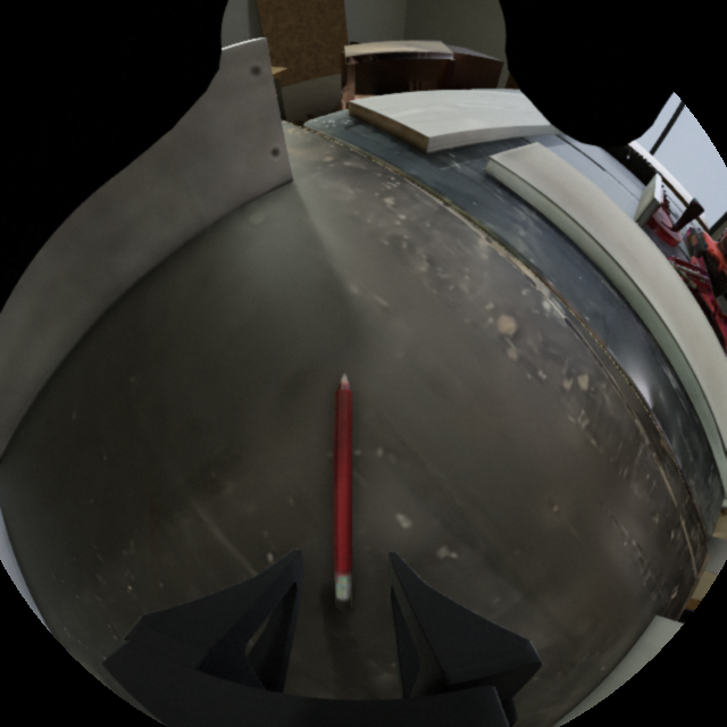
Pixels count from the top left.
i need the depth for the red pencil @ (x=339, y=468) 12.2 cm
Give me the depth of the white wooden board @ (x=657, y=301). 14.9 cm
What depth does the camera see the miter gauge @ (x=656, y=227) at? 20.9 cm
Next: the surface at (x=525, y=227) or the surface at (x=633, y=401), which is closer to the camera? the surface at (x=633, y=401)
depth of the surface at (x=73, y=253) 10.5 cm
